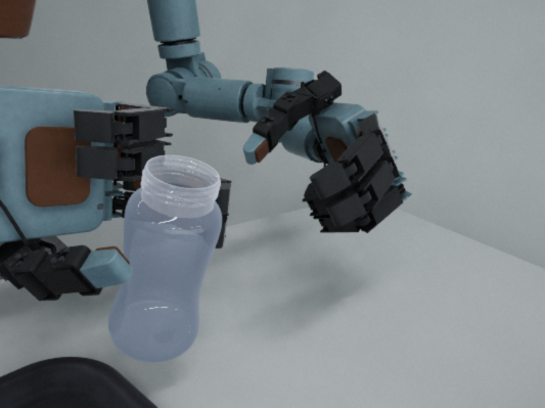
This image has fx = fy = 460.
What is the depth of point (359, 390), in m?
0.401
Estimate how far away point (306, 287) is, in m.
0.550
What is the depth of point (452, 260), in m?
0.696
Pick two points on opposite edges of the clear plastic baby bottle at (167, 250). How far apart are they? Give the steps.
Real size: about 14.9 cm
Endpoints: (151, 362), (182, 156)
Size in pixels = sqrt((182 - 151)^2 + (362 - 156)^2) = 208 px
